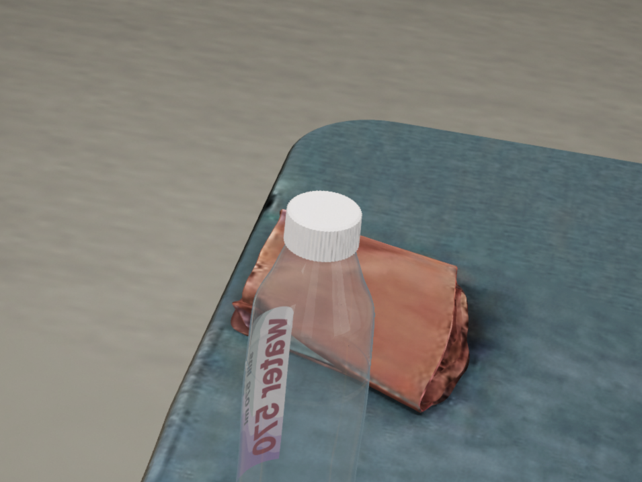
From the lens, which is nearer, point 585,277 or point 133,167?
point 585,277

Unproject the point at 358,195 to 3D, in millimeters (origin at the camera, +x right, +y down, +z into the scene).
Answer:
(24, -30, 1148)

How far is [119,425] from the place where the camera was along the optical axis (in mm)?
2094

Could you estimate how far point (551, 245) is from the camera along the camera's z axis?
1.118m

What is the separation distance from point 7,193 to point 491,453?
1659 millimetres

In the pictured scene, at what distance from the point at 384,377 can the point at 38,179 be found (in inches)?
64.63

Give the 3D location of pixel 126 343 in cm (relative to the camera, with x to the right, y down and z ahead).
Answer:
(-24.4, 12.9, 223.1)

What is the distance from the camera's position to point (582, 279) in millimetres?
1088

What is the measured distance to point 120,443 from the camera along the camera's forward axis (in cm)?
206.7

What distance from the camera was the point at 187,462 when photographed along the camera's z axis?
2.990ft

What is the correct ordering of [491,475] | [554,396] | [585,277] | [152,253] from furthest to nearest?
[152,253], [585,277], [554,396], [491,475]

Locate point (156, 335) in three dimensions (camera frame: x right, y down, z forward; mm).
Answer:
(-208, 120, 2249)

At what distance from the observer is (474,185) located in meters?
1.171

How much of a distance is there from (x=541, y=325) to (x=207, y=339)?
0.198 meters

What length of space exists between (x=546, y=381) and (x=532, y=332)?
0.047 m

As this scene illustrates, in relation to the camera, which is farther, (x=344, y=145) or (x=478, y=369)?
(x=344, y=145)

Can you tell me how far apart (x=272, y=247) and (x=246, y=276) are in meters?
0.027

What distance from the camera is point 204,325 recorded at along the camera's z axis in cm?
227.6

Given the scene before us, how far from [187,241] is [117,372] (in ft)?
1.020

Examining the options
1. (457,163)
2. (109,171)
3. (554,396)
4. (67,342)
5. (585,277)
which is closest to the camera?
(554,396)

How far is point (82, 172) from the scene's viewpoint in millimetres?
2566

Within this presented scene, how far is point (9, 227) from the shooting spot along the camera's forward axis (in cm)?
242.8

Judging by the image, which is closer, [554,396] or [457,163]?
[554,396]
